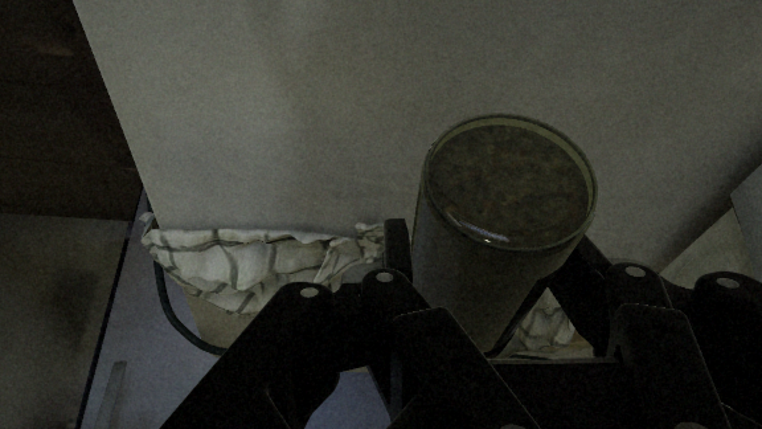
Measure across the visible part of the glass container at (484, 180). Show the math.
Actual size ≈ 4.2 cm
Opposite edges: (421, 169), (559, 268)
Size in the image = √((559 - 421)² + (268 - 169)²) = 170 px
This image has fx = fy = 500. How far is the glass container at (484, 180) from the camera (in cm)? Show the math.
Depth = focal length · actual size / size in the image = 500 · 4.2 / 170 = 12.4 cm
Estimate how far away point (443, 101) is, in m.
0.23
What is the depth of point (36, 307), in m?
1.61
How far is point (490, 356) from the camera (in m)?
0.18
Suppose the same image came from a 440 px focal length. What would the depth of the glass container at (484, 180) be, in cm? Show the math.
Depth = focal length · actual size / size in the image = 440 · 4.2 / 170 = 10.9 cm
